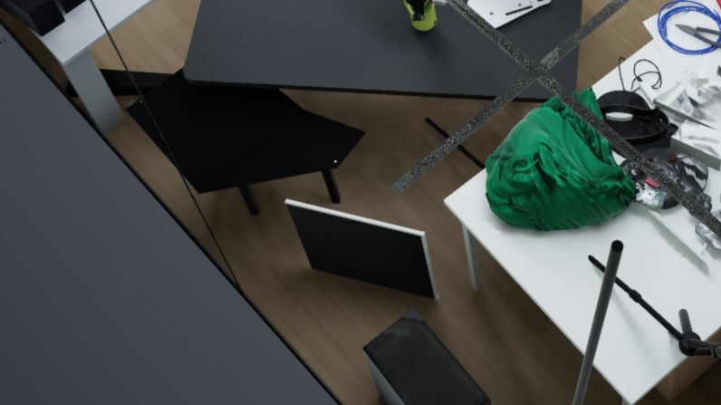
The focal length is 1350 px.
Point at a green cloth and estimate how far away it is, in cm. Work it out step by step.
Location: (561, 178)
Edge pixels: (506, 138), (602, 222)
Span in the image = sqrt((602 - 506)^2 + (222 - 138)^2) = 128 px
Actual span ≈ 39.1 cm
Depth = focal length * actual span / span in the image = 1350 * 39.1 / 128 = 412.4 cm
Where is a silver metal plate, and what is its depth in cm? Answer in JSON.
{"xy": [504, 11], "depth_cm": 455.3}
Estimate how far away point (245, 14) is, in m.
4.643
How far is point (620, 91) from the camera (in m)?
4.394
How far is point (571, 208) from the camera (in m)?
4.016
